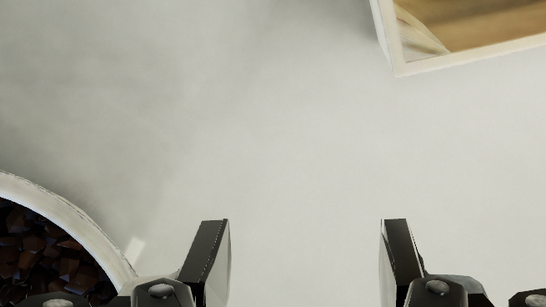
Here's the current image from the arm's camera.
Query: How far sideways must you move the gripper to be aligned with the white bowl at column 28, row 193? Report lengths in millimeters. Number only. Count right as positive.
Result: -96
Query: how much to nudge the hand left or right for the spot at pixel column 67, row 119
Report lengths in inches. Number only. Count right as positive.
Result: -4.0
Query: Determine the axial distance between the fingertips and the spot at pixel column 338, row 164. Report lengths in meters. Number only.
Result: 0.116
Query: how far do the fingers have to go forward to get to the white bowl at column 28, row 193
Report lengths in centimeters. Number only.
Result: 5.8
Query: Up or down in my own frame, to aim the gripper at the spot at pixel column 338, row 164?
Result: down
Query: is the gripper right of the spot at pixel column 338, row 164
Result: no
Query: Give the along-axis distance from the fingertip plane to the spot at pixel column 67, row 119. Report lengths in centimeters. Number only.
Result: 11.7
